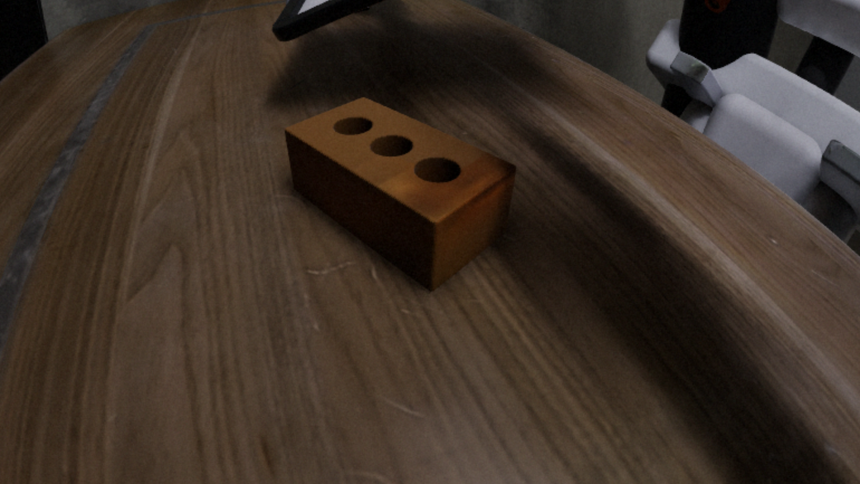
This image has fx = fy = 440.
the orange block seen at (354, 157) distance to camera	7 inches
